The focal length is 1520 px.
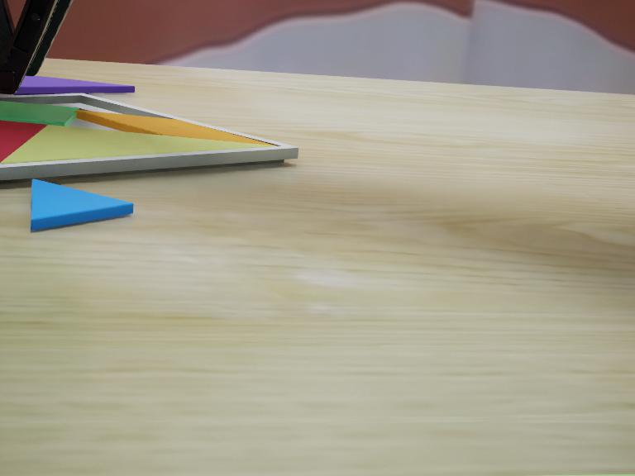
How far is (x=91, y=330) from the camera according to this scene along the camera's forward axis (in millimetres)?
317

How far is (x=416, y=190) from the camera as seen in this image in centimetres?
51.3

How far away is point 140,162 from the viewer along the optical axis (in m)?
0.487

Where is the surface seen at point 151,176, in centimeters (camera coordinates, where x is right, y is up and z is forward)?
(-5.4, 2.0, 49.3)

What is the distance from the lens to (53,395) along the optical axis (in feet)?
0.901

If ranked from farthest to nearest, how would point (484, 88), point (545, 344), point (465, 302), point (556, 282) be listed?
point (484, 88) → point (556, 282) → point (465, 302) → point (545, 344)

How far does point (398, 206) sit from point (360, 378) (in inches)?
7.31

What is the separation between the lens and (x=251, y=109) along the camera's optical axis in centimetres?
67.2

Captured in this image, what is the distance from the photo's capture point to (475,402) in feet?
0.963

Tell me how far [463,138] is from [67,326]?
13.85 inches

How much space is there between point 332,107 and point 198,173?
0.674ft

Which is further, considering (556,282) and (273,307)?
(556,282)

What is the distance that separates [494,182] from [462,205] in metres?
0.053

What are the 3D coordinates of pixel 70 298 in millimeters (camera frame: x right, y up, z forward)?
(-55, -14, 339)

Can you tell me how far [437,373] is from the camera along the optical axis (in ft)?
1.017

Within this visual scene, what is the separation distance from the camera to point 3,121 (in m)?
0.534

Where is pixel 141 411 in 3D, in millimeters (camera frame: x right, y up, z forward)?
(-31, -31, 270)

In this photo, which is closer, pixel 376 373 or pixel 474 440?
pixel 474 440

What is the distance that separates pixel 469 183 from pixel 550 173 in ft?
0.170

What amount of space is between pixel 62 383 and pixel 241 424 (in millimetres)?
37

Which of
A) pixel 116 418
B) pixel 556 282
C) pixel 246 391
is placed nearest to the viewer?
pixel 116 418

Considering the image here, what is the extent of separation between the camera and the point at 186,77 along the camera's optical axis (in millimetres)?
766

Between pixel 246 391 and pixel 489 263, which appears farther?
pixel 489 263
